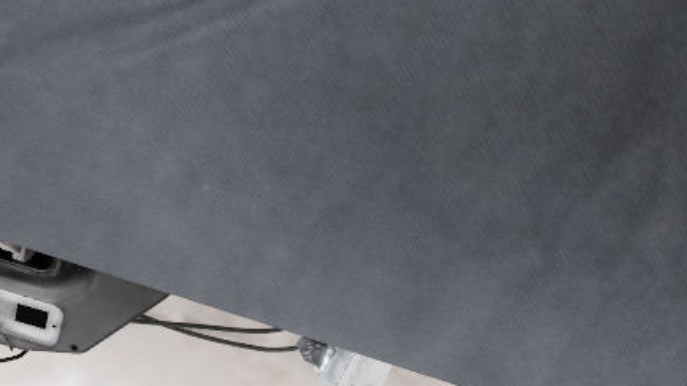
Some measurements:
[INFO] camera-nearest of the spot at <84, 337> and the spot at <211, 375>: the spot at <84, 337>
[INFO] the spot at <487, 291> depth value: 26.5 centimeters
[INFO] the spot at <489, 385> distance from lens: 28.5 centimeters
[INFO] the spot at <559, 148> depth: 24.0 centimeters
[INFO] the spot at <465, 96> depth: 23.4 centimeters
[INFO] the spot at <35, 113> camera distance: 24.3 centimeters
